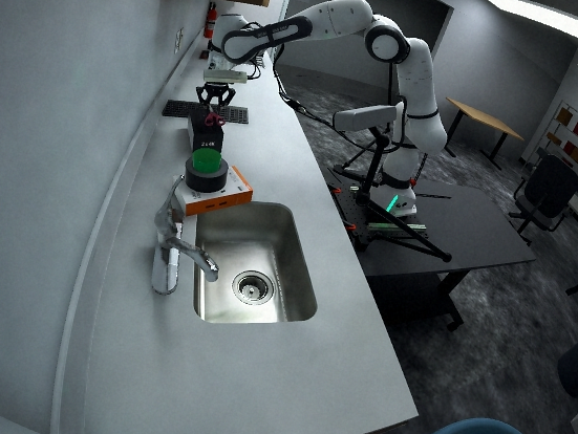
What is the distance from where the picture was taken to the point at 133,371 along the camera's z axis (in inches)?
17.40

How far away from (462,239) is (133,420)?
4.359 ft

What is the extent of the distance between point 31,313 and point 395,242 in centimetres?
87.3

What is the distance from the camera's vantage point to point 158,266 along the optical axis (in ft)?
1.981

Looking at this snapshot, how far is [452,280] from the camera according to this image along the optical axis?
1719 millimetres

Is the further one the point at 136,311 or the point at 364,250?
the point at 364,250

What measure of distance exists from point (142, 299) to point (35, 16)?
523mm

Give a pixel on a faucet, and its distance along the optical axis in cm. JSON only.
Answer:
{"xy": [206, 262], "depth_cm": 48.5}

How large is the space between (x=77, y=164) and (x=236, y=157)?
0.631 meters

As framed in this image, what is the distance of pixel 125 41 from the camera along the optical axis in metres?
0.538

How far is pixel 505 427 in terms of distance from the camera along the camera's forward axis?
0.506 meters

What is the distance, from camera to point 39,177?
0.300 meters

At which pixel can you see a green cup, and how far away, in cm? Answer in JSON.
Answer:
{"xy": [212, 159], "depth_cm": 81.1}

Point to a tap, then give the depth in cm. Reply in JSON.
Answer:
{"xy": [163, 279], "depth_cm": 58.8}

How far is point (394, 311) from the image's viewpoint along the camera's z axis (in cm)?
152.6

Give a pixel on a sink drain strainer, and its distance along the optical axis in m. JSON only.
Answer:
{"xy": [245, 287], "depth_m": 0.856}

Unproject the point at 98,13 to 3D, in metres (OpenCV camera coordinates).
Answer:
(-0.326, -0.335, 0.357)

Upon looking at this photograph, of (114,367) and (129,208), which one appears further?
(129,208)

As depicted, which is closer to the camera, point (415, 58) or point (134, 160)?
point (415, 58)

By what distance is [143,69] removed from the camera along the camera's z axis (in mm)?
757

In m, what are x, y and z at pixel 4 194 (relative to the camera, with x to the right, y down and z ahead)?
(-0.304, -0.021, 0.224)
